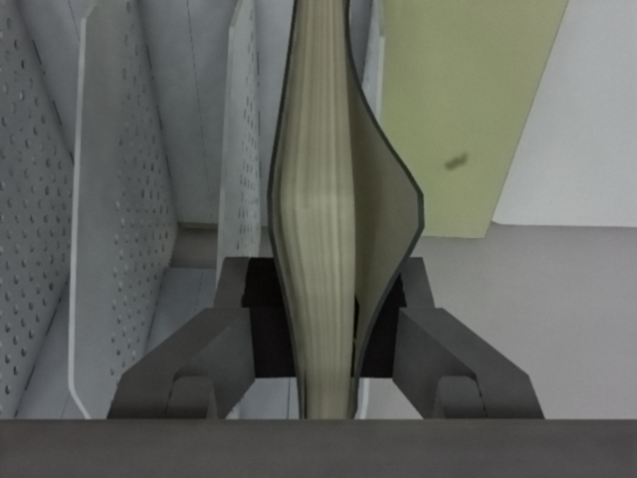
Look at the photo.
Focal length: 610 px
For this image, determine the depth of the dark blue gray book at (339, 251). Use millimetres. Return JSON. -> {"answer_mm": 88}
Could you estimate how far the spot at (395, 428) is from the camera? Use millimetres. Return JSON. -> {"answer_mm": 74}
What's the depth of the spot at (524, 202) in this frame? Use millimetres. Return JSON. -> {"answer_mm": 586}
Is the spot at (488, 455) at a shallower depth than the spot at (164, 88)? Return JSON. -> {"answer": true}
camera to the spot at (360, 110) distance pls
Use millimetres. Return JSON. -> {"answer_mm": 100}
What's the camera depth reading for the spot at (616, 384)? Use millimetres. Return JSON. -> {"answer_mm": 500}
